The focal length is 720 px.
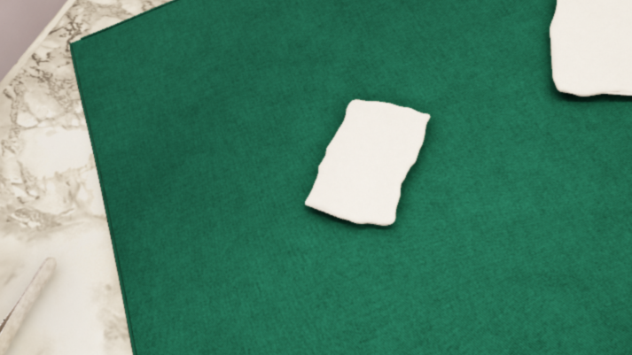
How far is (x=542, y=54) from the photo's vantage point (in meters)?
0.40

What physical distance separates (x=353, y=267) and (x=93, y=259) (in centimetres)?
14.4

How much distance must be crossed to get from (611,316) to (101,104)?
0.32 metres

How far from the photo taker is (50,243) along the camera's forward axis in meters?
0.40

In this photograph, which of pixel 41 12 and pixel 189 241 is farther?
pixel 41 12

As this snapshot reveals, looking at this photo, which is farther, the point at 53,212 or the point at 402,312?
the point at 53,212

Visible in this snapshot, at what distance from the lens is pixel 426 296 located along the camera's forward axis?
34.1cm

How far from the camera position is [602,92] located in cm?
37.5

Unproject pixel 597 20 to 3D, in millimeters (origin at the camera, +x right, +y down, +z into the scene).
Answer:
(156, -87, 400)

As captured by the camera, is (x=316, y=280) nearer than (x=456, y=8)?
Yes

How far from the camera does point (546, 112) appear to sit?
0.38 m

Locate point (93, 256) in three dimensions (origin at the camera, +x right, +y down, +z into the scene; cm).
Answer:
(-12.2, 4.3, 39.3)

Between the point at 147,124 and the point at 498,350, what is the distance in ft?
0.79

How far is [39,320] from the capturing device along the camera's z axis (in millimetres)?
378

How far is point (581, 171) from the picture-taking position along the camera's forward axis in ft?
1.18

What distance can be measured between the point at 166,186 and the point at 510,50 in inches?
8.24

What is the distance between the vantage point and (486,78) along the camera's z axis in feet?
1.32
